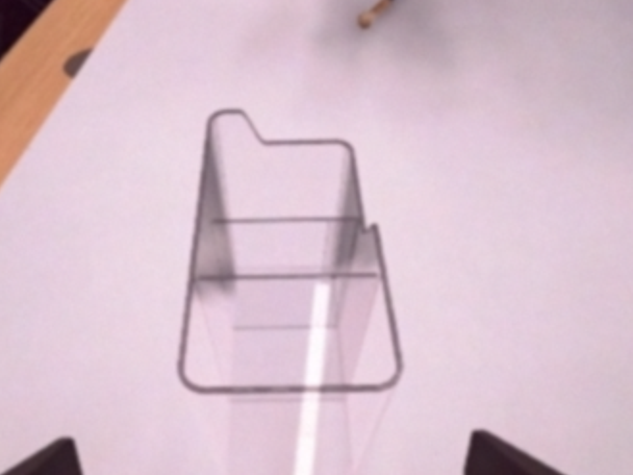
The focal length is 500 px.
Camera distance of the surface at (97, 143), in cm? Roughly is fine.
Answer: 35 cm.
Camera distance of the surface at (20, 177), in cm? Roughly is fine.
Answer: 33 cm.
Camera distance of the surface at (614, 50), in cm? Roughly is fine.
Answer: 46 cm.
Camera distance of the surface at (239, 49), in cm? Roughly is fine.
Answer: 45 cm.
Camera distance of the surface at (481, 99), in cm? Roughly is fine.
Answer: 41 cm.
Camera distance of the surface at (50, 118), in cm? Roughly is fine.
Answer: 37 cm.
